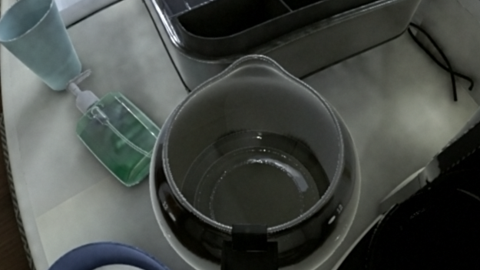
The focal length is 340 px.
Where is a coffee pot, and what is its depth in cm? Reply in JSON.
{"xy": [276, 194], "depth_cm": 30.8}
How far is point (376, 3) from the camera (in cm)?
30.3
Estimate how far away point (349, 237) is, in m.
0.342
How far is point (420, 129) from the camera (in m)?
0.396
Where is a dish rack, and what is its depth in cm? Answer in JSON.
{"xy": [392, 18], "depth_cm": 33.4}
